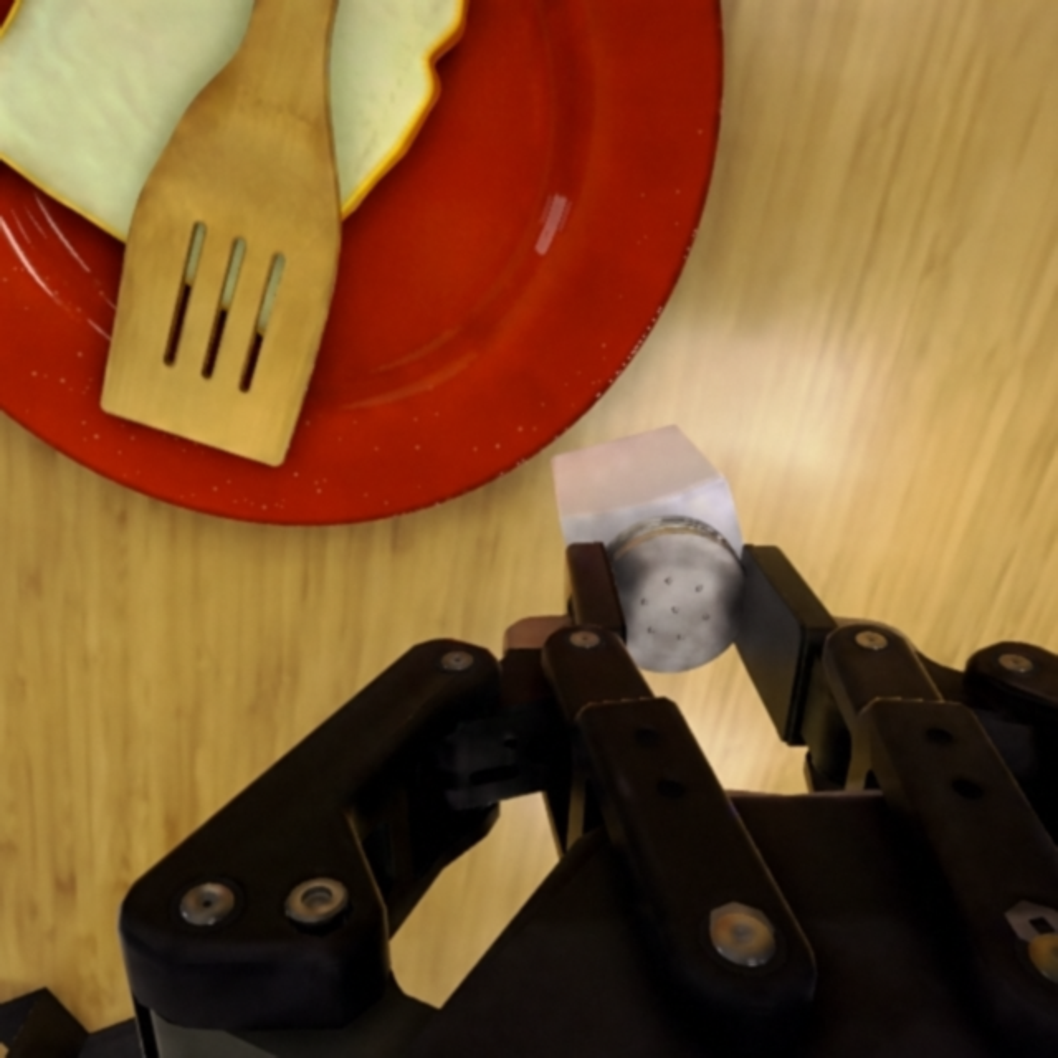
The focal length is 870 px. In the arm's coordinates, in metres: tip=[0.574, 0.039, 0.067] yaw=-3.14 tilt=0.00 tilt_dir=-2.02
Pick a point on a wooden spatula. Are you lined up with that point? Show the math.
Wooden spatula: pixel (257, 126)
Going straight down, the gripper lands at: (628, 483)
Offset right in the image: about -0.102 m
Offset up in the image: about 0.085 m
Image right, in the arm's axes = (cos(yaw), sin(yaw)) = (cos(-3.14), sin(-3.14)) = (-1.000, -0.002)
Image up, in the arm's axes = (-sin(yaw), cos(yaw)) = (0.002, -1.000)
Move = offset right * image right + offset up * image up = -0.102 * (-1.000, -0.002) + 0.085 * (0.002, -1.000) = (0.102, -0.085) m
Goal = tip + move = (0.574, 0.039) + (0.102, -0.085) = (0.676, -0.046) m
Distance to move = sqrt(0.102^2 + (-0.085)^2) = 0.133 m
Lined up (within 0.02 m)? 0.133 >= 0.02, so no
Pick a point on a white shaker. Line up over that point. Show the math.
White shaker: pixel (643, 467)
Going straight down, the gripper lands at: (628, 483)
Offset right in the image: about -0.002 m
Offset up in the image: about 0.014 m
Image right, in the arm's axes = (cos(yaw), sin(yaw)) = (cos(-3.14), sin(-3.14)) = (-1.000, -0.002)
Image up, in the arm's axes = (-sin(yaw), cos(yaw)) = (0.002, -1.000)
Move = offset right * image right + offset up * image up = -0.002 * (-1.000, -0.002) + 0.014 * (0.002, -1.000) = (0.002, -0.014) m
Goal = tip + move = (0.574, 0.039) + (0.002, -0.014) = (0.576, 0.025) m
Distance to move = sqrt(0.002^2 + (-0.014)^2) = 0.014 m
Lined up before the move (within 0.02 m)? 0.014 < 0.02, so yes
